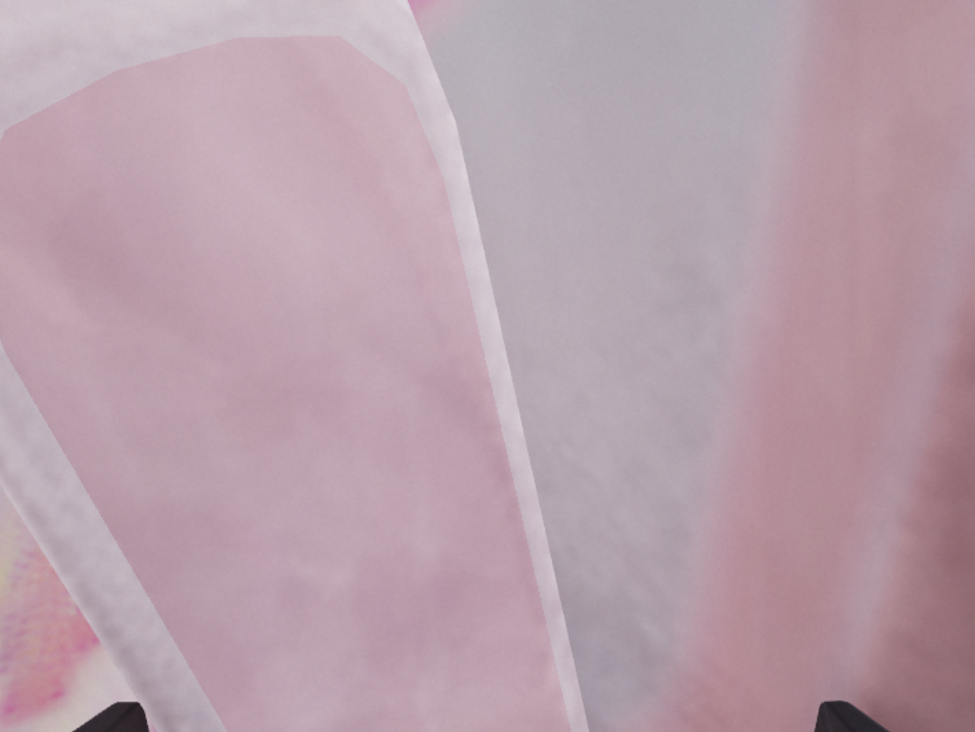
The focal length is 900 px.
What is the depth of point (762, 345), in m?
0.132
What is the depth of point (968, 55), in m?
0.101
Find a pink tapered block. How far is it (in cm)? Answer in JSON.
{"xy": [118, 127], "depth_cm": 6.3}
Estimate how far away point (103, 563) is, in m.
0.070
